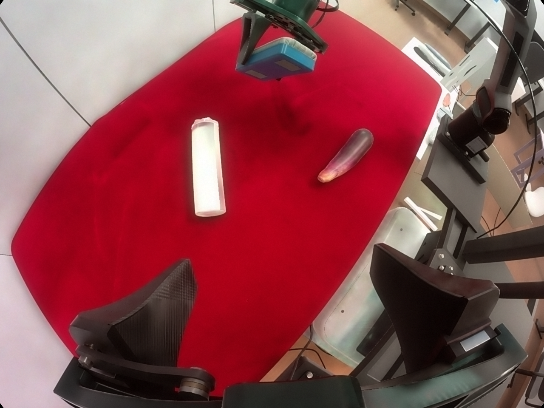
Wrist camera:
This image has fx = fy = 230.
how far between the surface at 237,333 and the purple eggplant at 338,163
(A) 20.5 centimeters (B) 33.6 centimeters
(B)
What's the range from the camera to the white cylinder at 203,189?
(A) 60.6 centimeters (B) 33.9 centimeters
(B)
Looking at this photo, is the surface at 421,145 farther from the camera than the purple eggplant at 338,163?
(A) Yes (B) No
(A)
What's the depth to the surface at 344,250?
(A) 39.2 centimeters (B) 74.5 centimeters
(A)
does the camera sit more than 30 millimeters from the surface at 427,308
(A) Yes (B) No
(A)
